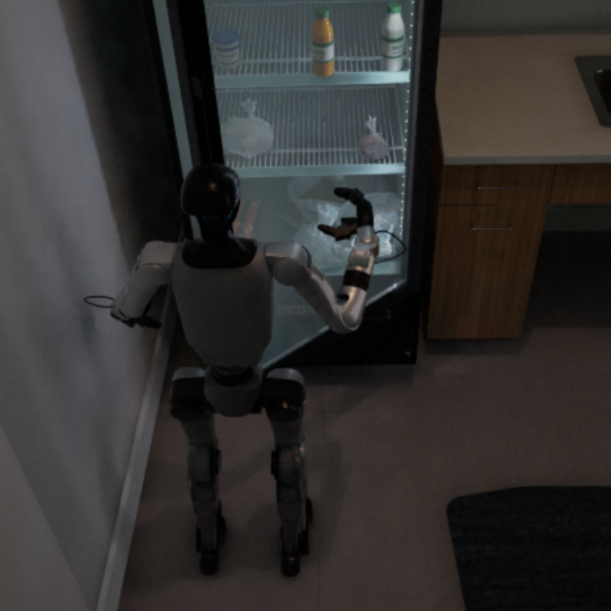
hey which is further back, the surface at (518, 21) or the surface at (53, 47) The surface at (518, 21).
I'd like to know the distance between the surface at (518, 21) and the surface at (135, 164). Around 1.40 metres.
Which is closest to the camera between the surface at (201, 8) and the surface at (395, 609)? The surface at (201, 8).
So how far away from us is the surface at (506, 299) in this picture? Around 2.79 metres.
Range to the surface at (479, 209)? Around 2.54 metres.
